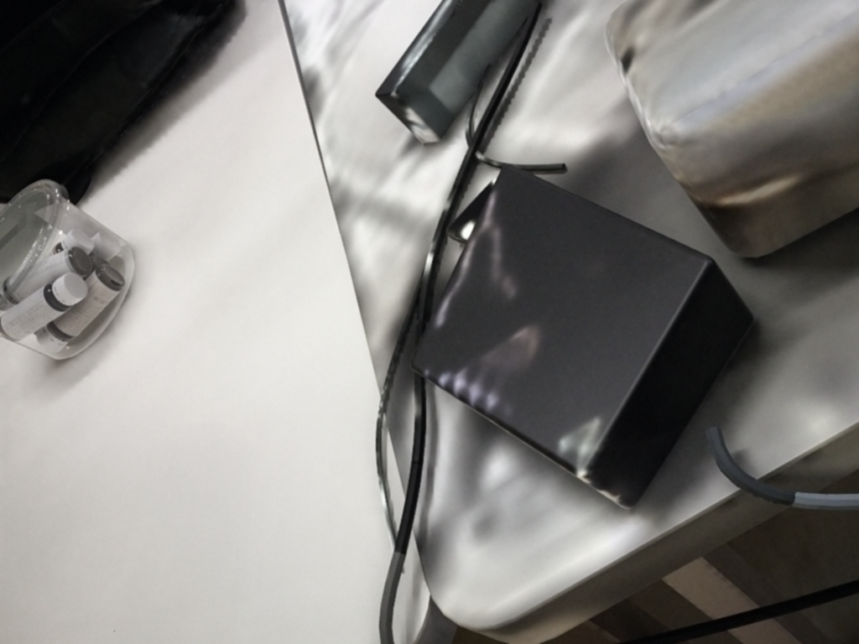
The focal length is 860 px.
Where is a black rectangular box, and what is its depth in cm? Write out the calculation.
Location: (565, 276)
Edges: (507, 432), (641, 224)
Span in pixels = √((641 - 507)² + (432 - 224)²) = 247 px
Actual span ≈ 9.2 cm
Depth = focal length · actual span / span in pixels = 860 · 9.2 / 247 = 32.0 cm
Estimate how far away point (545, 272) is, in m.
0.344
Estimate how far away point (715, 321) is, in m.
0.308
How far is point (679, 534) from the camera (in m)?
0.310
